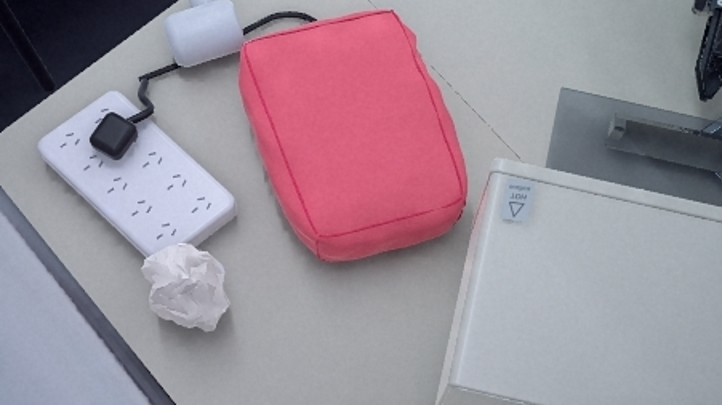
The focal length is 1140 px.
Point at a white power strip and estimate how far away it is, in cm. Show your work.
Position in the image: (112, 149)
Edge pixels: (95, 209), (179, 147)
Size in the image = sqrt((179 - 95)**2 + (209 - 147)**2) = 104 px
Real size ~ 9.1 cm
Depth = focal length * real size / size in the image = 1140 * 9.1 / 104 = 99.8 cm
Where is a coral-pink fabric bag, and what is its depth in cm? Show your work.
Position in the image: (306, 111)
Edge pixels: (316, 21), (395, 249)
Size in the image = sqrt((395 - 316)**2 + (249 - 21)**2) = 241 px
Real size ~ 22.1 cm
Depth = focal length * real size / size in the image = 1140 * 22.1 / 241 = 104.5 cm
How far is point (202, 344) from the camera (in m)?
0.985
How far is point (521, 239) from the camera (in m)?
0.841
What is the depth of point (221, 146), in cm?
105.1
